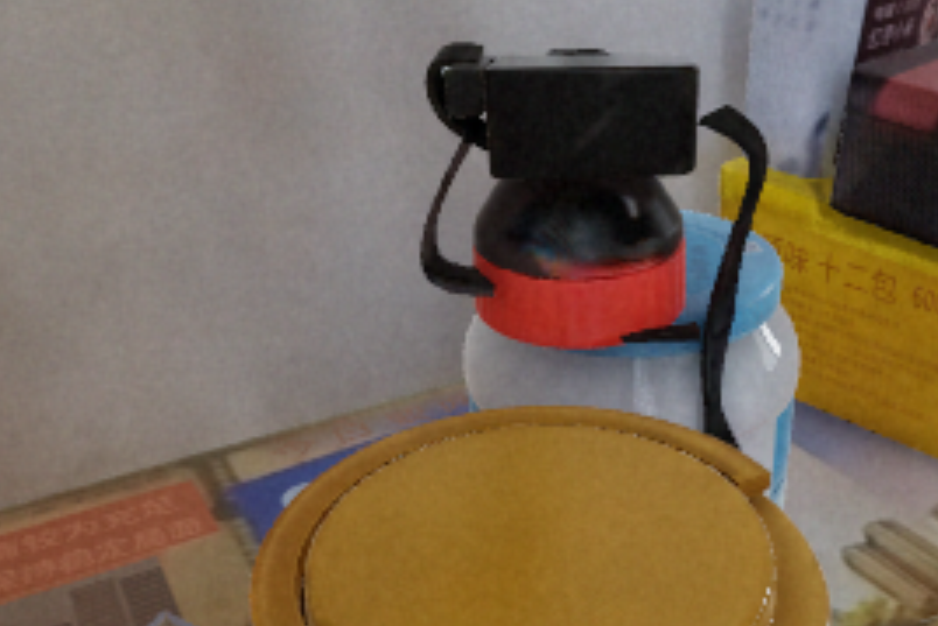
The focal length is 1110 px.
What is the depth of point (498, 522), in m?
0.24
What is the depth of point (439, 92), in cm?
38.7
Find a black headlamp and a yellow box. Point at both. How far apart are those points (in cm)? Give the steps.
Black headlamp: pixel (568, 225), depth ≈ 37.7 cm
Yellow box: pixel (918, 337), depth ≈ 59.5 cm
Gap in the image plane ≈ 19.3 cm
Depth gap = 59.5 - 37.7 = 21.8 cm
Total distance = √(gap in the image plane² + depth gap²) = √(19.3² + 21.8²) = 29.1 cm
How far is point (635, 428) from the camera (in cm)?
28.0
